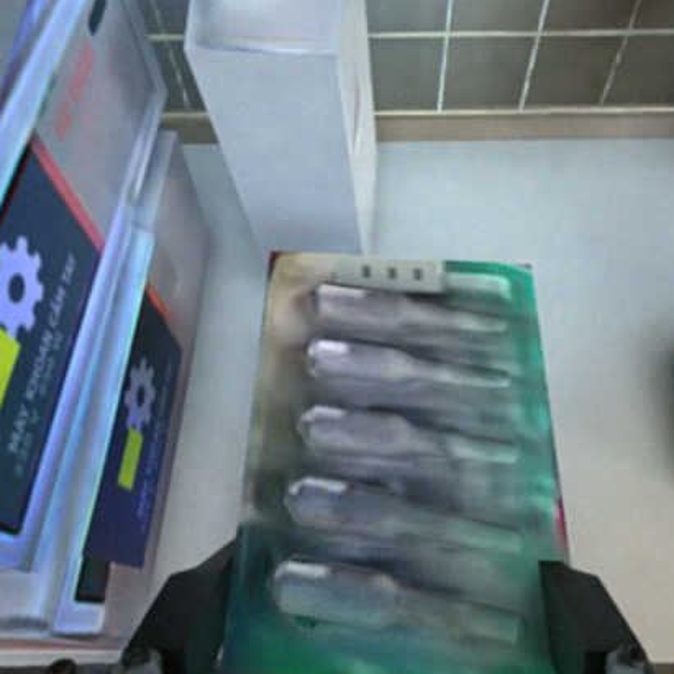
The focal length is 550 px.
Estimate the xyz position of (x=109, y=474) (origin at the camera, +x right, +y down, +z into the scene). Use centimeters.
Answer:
(-7.9, 4.8, 20.1)

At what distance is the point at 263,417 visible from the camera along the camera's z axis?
178 mm

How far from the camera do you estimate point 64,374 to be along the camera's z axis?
0.187 m

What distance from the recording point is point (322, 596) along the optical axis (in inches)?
5.54

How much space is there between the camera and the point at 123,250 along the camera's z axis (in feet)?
0.769

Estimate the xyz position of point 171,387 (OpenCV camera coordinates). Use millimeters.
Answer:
(-75, 23, 260)

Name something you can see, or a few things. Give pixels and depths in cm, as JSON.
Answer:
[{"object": "white carton", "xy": [269, 100], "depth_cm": 20.2}, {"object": "green blister card", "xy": [405, 387], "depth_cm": 17.7}]

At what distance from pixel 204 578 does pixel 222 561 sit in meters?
0.010

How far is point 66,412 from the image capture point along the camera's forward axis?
0.618ft

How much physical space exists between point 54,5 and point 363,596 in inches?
7.65

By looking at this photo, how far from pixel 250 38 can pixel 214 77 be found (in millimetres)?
18

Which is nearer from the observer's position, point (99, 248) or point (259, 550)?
point (259, 550)

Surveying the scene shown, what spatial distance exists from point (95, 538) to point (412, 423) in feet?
0.372

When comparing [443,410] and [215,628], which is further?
[443,410]

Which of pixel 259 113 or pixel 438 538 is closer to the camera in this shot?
pixel 438 538

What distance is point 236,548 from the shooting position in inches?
6.27

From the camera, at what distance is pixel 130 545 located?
0.217 metres

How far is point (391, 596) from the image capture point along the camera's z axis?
0.462 ft
